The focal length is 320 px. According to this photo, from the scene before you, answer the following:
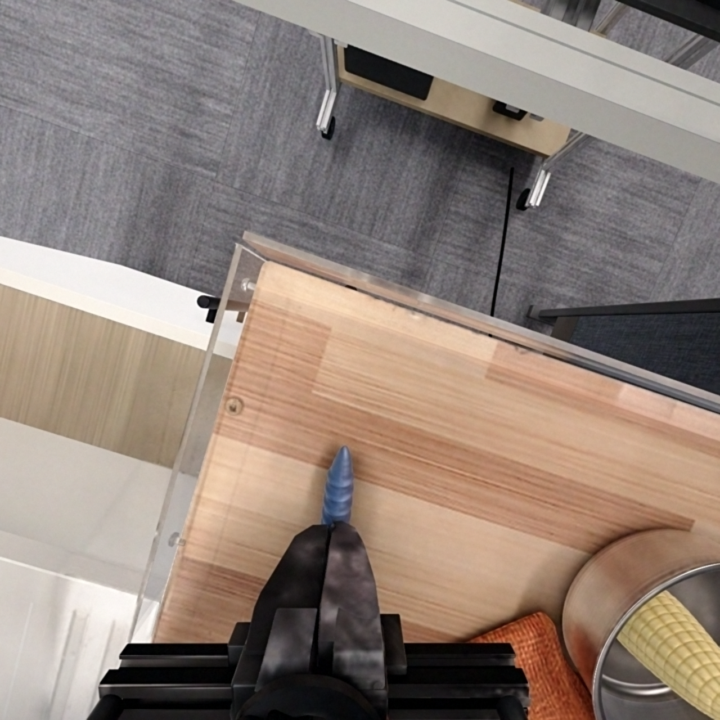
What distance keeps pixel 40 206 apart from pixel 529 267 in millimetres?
1082

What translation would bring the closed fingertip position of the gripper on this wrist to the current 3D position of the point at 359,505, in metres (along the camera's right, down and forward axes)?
(0.010, -0.005, 0.023)

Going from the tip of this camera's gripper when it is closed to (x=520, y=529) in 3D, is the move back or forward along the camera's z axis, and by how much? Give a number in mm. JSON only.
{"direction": "forward", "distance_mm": 25}

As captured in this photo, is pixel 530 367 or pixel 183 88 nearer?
pixel 530 367

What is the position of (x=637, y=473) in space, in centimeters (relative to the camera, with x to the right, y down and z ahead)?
(12.3, 5.0, 14.1)

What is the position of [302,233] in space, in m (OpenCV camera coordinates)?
(-0.127, -0.278, 0.704)

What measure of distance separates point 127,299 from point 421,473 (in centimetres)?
29.6

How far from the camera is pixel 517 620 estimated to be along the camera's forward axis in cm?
14.7

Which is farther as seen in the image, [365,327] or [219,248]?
[219,248]

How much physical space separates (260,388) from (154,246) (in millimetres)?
749

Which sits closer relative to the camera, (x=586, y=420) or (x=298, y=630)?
(x=298, y=630)

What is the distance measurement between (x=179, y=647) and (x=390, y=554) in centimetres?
9.0

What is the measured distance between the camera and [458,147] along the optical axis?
0.686 meters

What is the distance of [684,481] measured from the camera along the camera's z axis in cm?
14.2

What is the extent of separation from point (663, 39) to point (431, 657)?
1127 millimetres

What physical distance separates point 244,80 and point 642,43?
2.735 ft

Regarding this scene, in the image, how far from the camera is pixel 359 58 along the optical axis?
0.545m

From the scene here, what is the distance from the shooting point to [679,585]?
14.6cm

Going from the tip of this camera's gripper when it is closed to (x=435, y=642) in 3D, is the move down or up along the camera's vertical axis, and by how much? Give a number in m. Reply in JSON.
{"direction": "down", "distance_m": 0.063}

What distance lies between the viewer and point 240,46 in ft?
2.162

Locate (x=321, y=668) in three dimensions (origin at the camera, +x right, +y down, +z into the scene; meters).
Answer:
(-0.009, 0.070, 0.073)

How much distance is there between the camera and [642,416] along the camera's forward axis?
0.138 metres

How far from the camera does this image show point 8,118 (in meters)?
0.671

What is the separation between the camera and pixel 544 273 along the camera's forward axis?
719mm

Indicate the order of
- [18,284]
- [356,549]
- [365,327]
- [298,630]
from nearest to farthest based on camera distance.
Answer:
[298,630]
[356,549]
[365,327]
[18,284]

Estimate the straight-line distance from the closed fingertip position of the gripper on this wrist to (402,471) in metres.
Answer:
0.042

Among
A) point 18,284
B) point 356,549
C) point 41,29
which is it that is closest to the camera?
point 356,549
